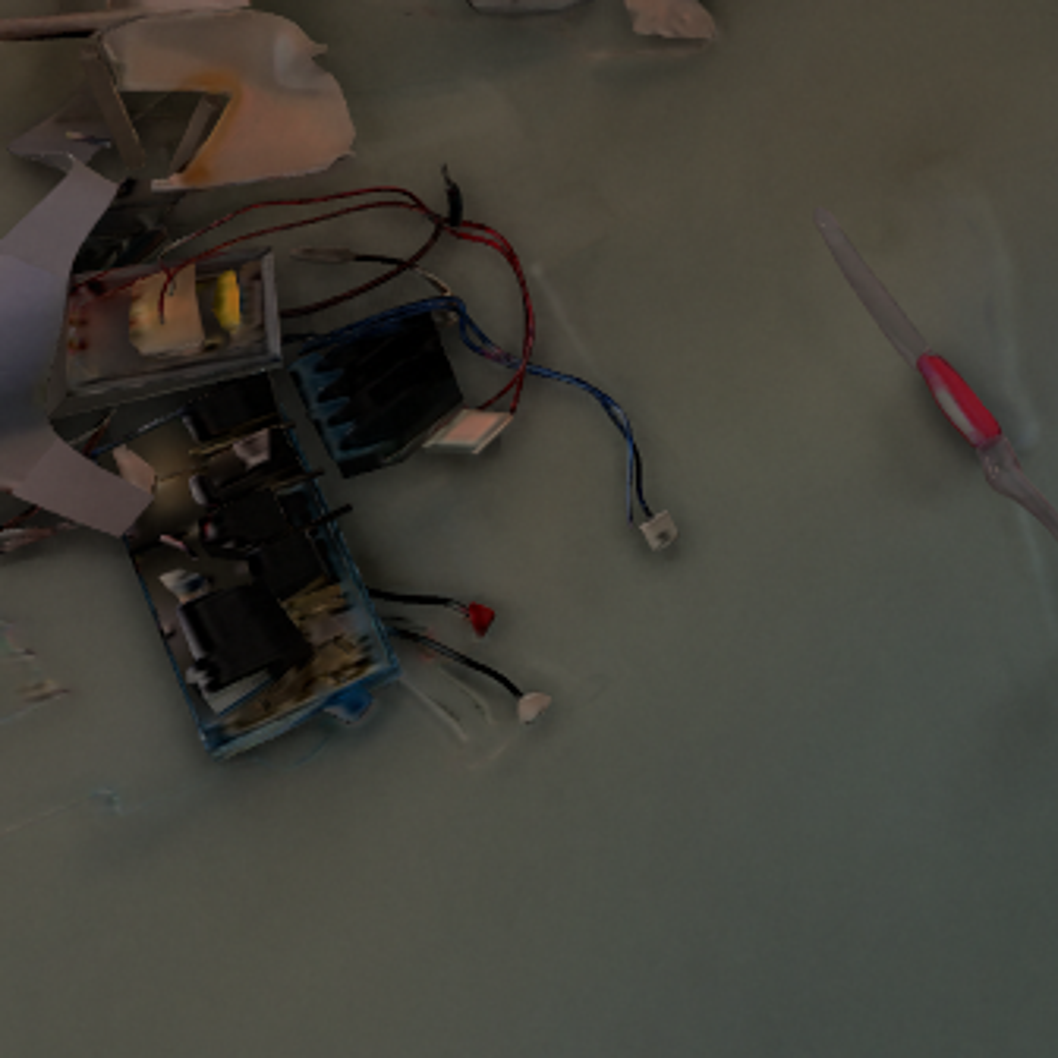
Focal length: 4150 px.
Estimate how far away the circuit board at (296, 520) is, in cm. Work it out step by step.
True size ≈ 12.2 cm
Opposite edges: (239, 377), (371, 708)
Size in the image = √((371 − 239)² + (708 − 377)²) = 356 px
Depth = focal length × true size ÷ size in the image = 4150 × 12.2 ÷ 356 = 142.2 cm
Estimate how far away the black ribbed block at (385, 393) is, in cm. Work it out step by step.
True size ≈ 4.4 cm
Opposite edges: (363, 334), (409, 456)
Size in the image = √((409 − 363)² + (456 − 334)²) = 130 px
Depth = focal length × true size ÷ size in the image = 4150 × 4.4 ÷ 130 = 140.5 cm
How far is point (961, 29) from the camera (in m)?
1.428
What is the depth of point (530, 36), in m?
1.447
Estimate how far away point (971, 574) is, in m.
1.354
